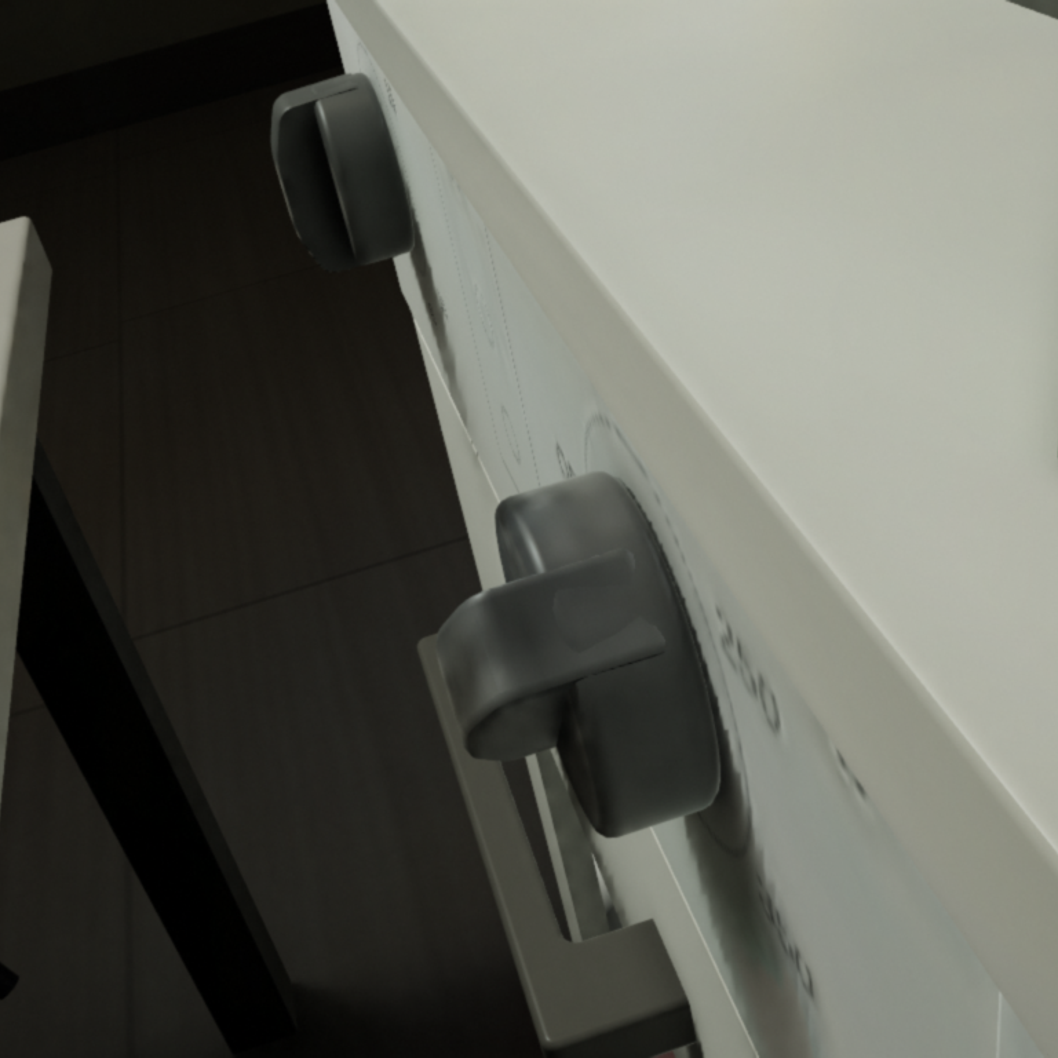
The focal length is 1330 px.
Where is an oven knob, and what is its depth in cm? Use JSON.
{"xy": [562, 644], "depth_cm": 13.3}
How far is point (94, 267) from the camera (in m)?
1.652
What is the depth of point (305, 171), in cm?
29.1
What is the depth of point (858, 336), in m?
0.070
